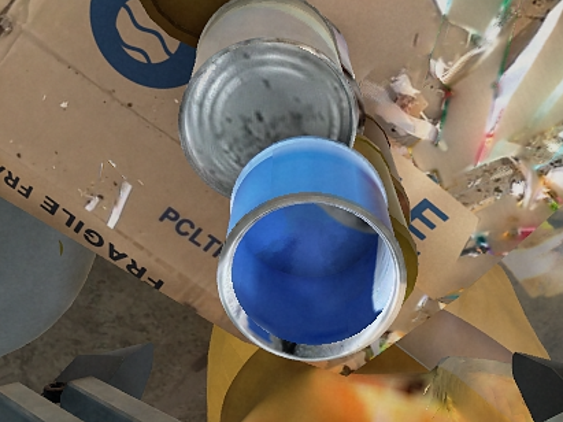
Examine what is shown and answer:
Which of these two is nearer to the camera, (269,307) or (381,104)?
(269,307)

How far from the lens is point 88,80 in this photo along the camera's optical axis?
52.4cm

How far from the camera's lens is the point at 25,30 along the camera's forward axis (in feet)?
1.666

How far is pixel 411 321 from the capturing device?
0.617 metres

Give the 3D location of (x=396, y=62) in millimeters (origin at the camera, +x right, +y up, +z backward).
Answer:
(78, 101, -519)

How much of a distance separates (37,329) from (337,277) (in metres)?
0.623

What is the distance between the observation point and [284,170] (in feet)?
0.961

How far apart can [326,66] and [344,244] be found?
8.0 centimetres

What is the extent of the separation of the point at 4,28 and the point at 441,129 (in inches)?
12.06

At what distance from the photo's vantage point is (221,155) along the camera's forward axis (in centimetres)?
32.8

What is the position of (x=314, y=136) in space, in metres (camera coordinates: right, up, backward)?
(0.014, 0.032, -0.323)

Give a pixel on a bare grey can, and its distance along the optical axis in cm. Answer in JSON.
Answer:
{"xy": [251, 89], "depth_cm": 31.5}

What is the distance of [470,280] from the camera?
1.967ft

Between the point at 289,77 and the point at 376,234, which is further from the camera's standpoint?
the point at 376,234

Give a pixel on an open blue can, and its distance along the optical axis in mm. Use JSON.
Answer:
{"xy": [296, 295], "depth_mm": 330}

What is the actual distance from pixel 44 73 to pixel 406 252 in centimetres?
29.8

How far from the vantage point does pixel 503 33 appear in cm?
51.0

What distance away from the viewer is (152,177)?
558 millimetres

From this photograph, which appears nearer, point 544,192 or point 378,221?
point 378,221
